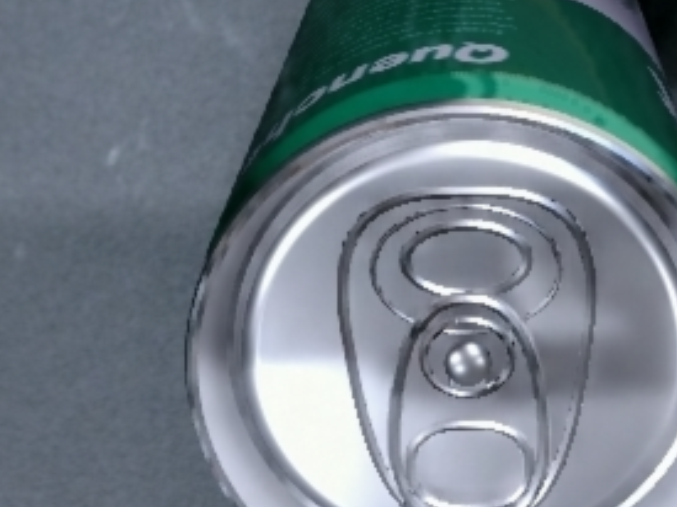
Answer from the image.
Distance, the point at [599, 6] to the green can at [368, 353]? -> 2.5 in.
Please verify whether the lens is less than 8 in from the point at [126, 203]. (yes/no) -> No.
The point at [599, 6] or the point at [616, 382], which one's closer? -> The point at [616, 382].
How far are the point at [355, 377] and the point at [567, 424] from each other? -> 0.8 in.
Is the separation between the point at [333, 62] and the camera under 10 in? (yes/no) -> Yes.
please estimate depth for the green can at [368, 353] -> 6.8 in.
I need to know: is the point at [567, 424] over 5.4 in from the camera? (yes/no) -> Yes.
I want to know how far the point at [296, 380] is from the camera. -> 6.9 in.
